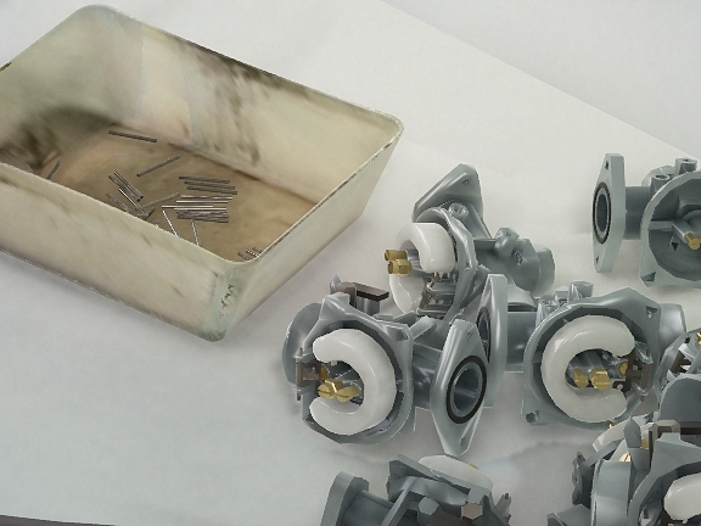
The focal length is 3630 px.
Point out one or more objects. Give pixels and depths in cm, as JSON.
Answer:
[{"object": "engine component", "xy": [605, 351], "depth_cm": 143.0}]

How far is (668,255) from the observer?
4.940 feet

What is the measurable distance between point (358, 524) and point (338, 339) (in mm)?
90

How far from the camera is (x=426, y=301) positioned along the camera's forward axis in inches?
57.56

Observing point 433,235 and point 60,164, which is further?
point 60,164

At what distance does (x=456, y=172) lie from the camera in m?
1.493

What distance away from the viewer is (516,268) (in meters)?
1.484

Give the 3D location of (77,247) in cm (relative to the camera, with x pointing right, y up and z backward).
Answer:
(-11.3, 0.6, -149.8)

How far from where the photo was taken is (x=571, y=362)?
1418 millimetres

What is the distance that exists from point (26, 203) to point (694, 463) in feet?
1.237

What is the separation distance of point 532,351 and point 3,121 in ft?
0.897

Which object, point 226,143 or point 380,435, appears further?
point 226,143

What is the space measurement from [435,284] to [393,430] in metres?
0.074

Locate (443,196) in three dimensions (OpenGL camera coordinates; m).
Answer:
(0.038, 0.027, -1.496)

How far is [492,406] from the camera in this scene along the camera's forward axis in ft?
4.735

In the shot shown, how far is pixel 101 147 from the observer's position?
158.8 cm

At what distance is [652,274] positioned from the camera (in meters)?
1.502
